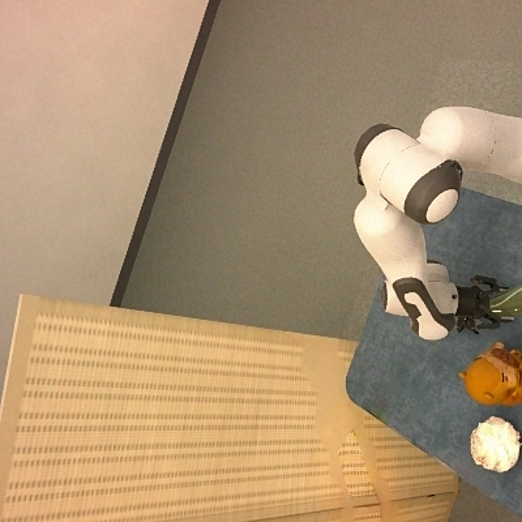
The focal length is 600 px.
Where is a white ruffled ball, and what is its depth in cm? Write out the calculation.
Position in the image: (500, 456)
Endpoints: (489, 469), (501, 418)
Span in pixels = √((501 - 489)² + (469 - 418)²) = 52 px
Actual span ≈ 12.2 cm
Distance from the camera = focal length · actual span / span in pixels = 600 · 12.2 / 52 = 140.8 cm
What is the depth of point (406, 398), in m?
1.716
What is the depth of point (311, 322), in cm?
309.3
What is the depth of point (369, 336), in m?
1.851
